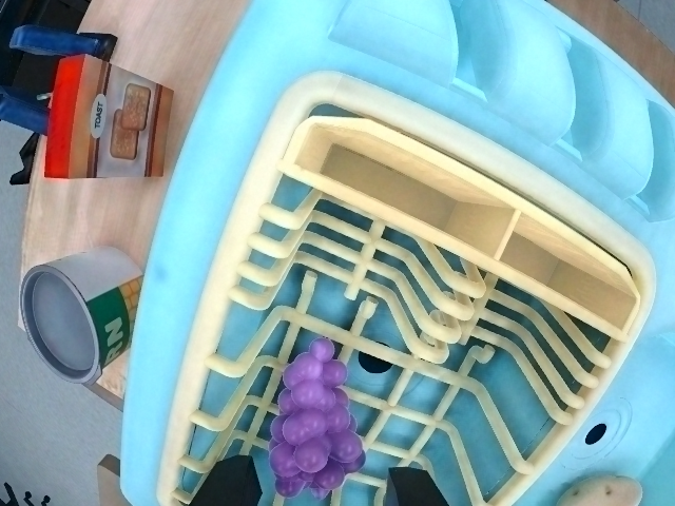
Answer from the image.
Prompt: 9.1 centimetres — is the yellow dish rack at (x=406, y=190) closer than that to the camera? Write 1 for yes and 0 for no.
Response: 0

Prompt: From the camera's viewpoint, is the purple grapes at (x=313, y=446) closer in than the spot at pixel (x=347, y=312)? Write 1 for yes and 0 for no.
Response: 1

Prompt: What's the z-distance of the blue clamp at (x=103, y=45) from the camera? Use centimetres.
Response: 14.7 centimetres.

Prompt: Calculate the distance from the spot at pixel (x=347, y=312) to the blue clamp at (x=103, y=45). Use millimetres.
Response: 205 millimetres.

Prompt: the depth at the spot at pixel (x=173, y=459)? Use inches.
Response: 3.9 inches.

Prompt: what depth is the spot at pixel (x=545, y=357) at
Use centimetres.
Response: 10.7 centimetres.

